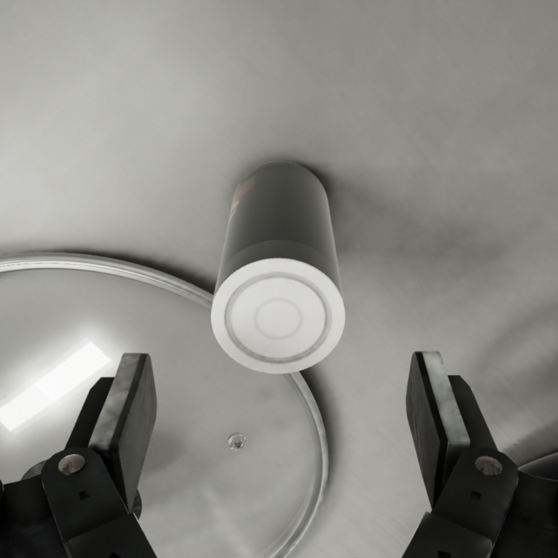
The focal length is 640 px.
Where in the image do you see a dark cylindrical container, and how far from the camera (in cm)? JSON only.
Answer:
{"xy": [301, 212], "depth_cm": 21.7}

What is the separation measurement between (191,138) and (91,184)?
48 millimetres

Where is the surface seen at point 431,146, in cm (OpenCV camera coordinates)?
(6.2, -5.4, 26.0)

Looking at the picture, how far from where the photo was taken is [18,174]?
0.267 metres

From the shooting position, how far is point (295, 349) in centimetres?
19.8

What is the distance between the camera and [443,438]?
5.44 inches

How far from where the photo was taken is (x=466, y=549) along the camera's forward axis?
0.108 meters

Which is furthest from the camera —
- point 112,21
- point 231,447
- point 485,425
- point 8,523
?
point 231,447

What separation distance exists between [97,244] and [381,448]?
0.590ft

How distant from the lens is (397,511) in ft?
1.191

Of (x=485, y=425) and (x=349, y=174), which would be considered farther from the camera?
(x=349, y=174)

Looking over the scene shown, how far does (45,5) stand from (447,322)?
0.705 feet

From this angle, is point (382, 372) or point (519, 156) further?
point (382, 372)

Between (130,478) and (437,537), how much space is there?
7.3cm

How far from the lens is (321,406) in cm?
32.6

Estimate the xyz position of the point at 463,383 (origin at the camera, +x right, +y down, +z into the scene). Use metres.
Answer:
(0.047, 0.026, 0.162)

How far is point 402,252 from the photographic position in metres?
0.283

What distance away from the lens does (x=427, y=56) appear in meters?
0.243
